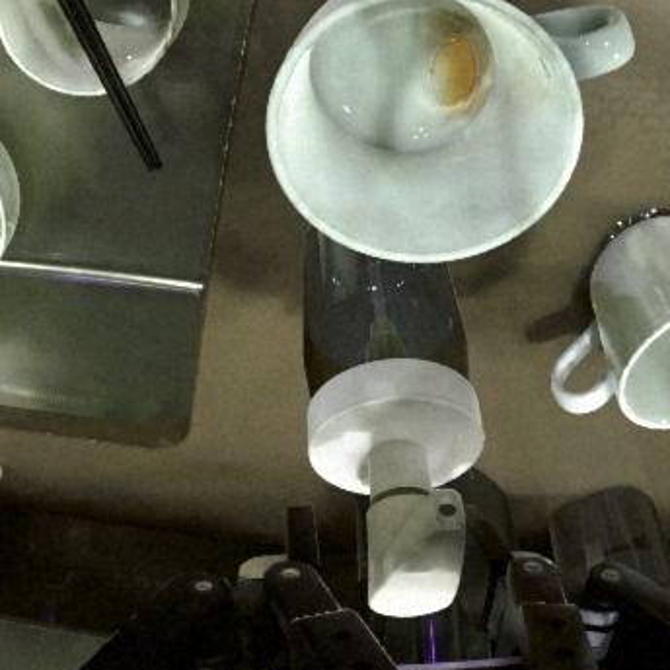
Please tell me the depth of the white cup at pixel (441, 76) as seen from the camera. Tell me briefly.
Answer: The camera is separated from the white cup at pixel (441, 76) by 0.199 m.
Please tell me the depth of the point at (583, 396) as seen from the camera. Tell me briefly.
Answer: The camera is separated from the point at (583, 396) by 0.243 m.
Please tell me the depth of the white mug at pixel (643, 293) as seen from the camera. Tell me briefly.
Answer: The camera is separated from the white mug at pixel (643, 293) by 0.221 m.
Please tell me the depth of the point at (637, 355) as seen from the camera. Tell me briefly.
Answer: The camera is separated from the point at (637, 355) by 0.215 m.
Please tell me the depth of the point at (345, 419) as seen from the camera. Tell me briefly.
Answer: The camera is separated from the point at (345, 419) by 0.168 m.
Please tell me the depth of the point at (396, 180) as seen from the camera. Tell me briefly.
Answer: The camera is separated from the point at (396, 180) by 0.209 m.
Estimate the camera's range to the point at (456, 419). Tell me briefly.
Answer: Looking through the camera, the point at (456, 419) is about 0.169 m away.
